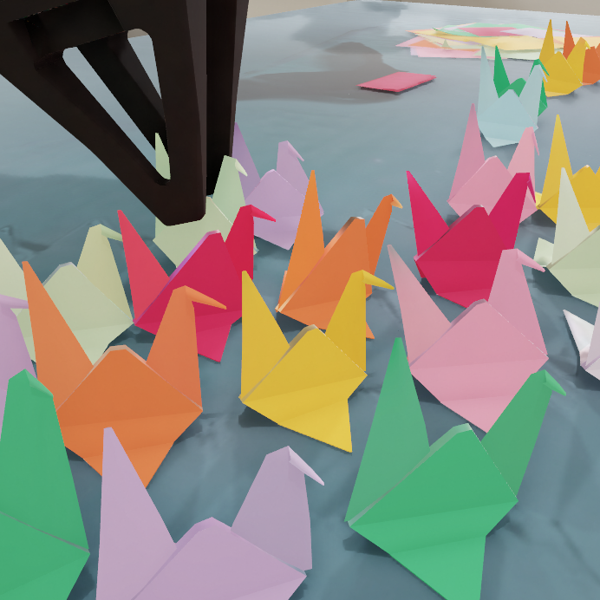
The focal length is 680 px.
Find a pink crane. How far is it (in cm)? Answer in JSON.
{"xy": [480, 358], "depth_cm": 17.8}
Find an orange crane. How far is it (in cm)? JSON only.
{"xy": [162, 394], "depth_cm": 15.9}
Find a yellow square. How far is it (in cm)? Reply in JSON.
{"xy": [531, 42], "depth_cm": 70.9}
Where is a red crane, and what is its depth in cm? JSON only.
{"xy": [478, 238], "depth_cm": 22.6}
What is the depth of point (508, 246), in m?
0.232
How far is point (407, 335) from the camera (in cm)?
17.2
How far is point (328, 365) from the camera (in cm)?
17.4
